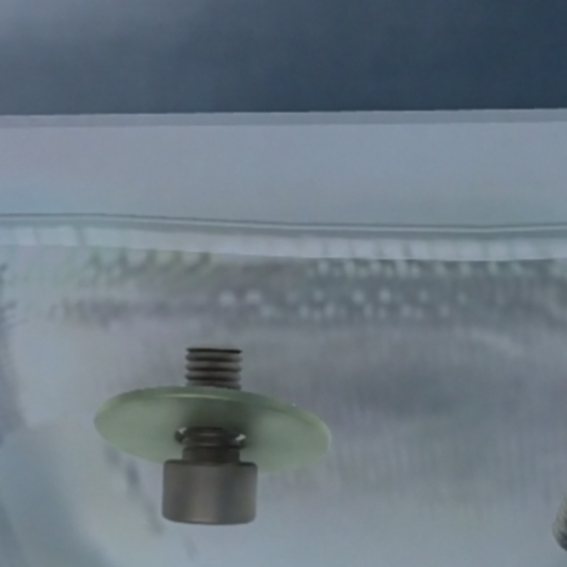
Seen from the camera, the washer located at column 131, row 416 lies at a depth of 13.7 centimeters.
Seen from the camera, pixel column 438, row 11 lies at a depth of 13.0 centimeters.
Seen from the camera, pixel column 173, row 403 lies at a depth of 13.2 centimeters.
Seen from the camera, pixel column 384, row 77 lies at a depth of 13.4 centimeters.
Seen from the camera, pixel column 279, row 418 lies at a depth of 13.4 centimeters.
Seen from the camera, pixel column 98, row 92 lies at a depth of 13.6 centimeters.
